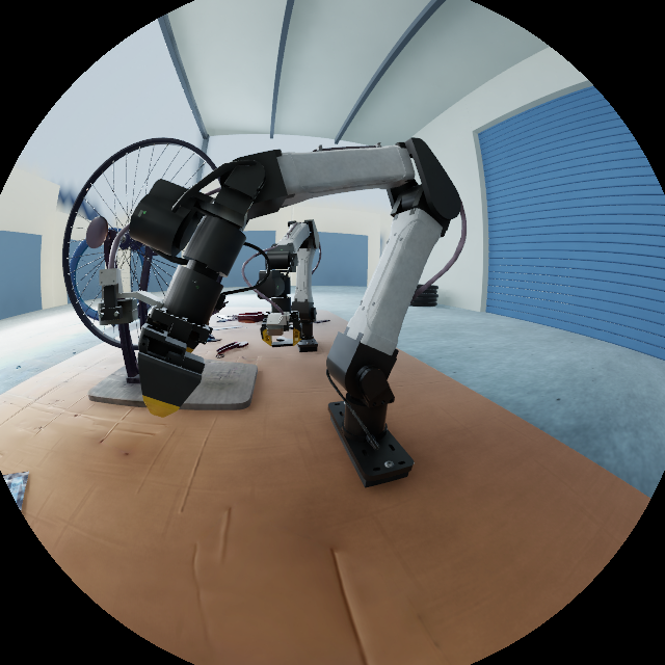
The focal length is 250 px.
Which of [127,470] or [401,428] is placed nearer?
[127,470]

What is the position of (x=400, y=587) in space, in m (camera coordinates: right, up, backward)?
(0.061, -0.229, -0.131)

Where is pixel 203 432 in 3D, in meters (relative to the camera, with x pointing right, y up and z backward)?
(-0.224, -0.174, -0.365)

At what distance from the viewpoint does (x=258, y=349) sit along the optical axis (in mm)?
878

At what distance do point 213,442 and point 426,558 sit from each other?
344 mm

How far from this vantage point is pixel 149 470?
24.9cm

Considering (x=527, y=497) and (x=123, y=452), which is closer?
(x=527, y=497)

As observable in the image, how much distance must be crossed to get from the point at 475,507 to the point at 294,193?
1.380 feet

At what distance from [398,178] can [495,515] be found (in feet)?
1.45

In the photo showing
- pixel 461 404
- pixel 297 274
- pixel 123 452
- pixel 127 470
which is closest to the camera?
pixel 127 470

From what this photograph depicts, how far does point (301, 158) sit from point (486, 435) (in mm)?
504

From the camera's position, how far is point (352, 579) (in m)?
0.15

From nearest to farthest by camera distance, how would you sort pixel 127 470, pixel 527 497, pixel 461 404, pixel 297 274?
1. pixel 527 497
2. pixel 127 470
3. pixel 461 404
4. pixel 297 274

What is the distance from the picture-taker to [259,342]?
98.0 cm

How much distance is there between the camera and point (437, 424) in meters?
0.41

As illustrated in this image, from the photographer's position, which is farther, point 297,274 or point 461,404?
point 297,274

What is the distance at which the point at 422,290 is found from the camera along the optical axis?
1.072 feet

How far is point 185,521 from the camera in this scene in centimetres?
18.7

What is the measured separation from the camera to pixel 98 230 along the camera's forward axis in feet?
1.03

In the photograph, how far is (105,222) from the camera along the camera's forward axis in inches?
12.40

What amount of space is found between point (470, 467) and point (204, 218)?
46.6cm

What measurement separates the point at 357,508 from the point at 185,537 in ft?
0.66

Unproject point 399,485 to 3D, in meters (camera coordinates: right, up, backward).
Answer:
(0.087, -0.199, -0.272)
